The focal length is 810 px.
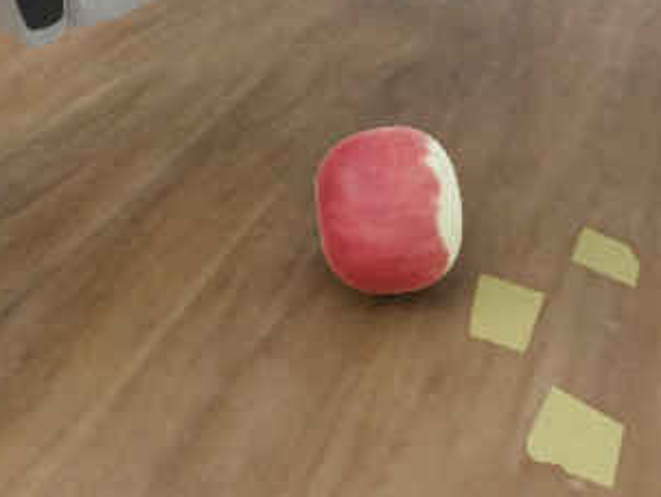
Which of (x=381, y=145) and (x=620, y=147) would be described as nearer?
(x=381, y=145)

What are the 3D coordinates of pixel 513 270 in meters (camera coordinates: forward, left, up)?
(0.385, -0.088, -0.010)

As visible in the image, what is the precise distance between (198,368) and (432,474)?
0.11 m

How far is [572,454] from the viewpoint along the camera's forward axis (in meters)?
0.31

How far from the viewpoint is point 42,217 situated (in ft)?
1.39

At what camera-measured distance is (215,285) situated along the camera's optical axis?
0.38 m

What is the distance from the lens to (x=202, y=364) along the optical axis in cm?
34.7

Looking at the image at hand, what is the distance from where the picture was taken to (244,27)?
580mm

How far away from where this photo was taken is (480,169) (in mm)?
447

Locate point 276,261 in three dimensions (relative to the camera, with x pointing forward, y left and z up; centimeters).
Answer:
(39.4, 2.4, -0.6)

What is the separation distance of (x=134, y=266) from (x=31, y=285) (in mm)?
44

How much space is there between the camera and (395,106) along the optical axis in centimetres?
49.9

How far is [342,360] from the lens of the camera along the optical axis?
0.35 m

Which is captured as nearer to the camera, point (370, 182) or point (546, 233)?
point (370, 182)

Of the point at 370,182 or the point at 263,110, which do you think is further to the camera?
the point at 263,110

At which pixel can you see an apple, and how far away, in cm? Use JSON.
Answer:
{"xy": [370, 202], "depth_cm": 32.9}

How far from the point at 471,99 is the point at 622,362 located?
0.22m

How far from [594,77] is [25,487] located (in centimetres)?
40.8
